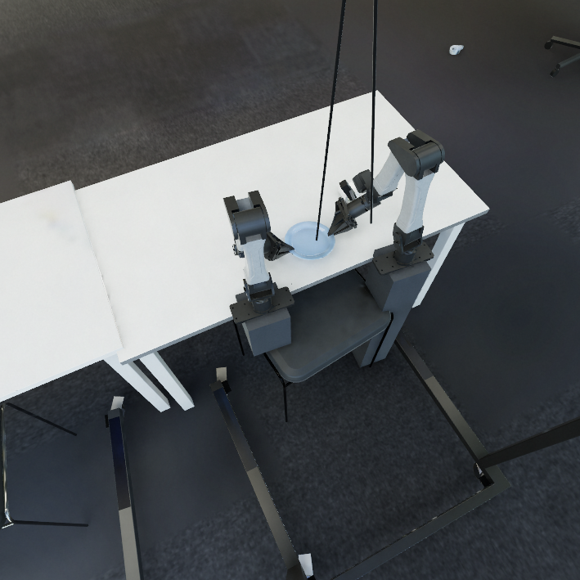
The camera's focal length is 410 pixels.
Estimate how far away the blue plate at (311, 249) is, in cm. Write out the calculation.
Actual size ≈ 17.5 cm
Edges: (284, 240), (335, 240)
Size in pixels = 335 − 284 = 51 px
Depth = focal length × actual size / size in pixels = 410 × 17.5 / 51 = 140.7 cm
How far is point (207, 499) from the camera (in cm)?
176.8
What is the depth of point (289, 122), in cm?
178.0
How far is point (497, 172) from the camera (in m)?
2.636
